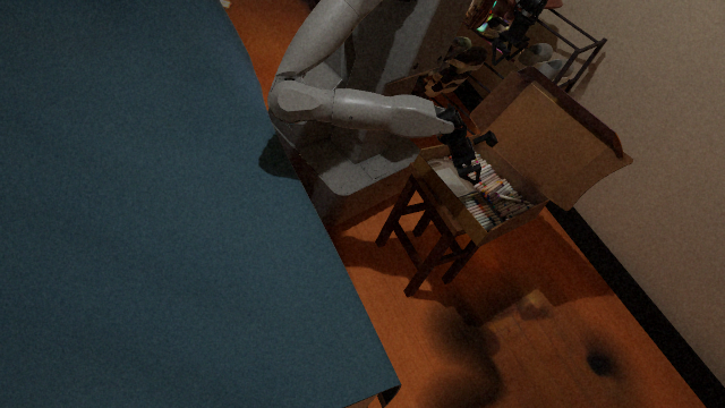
**Is the distance from the camera to pixel (30, 317) smaller than the distance from the camera to pixel (704, 211)? Yes or no?**
Yes

**Need the farther of pixel (262, 137) and pixel (570, 397) from the camera. Reply in plain English.**
I think pixel (570, 397).

**Distance of the stool seen at (459, 256) from the lens? Measure in metres. Reply in plain English.**
Roughly 1.82 metres from the viewpoint.

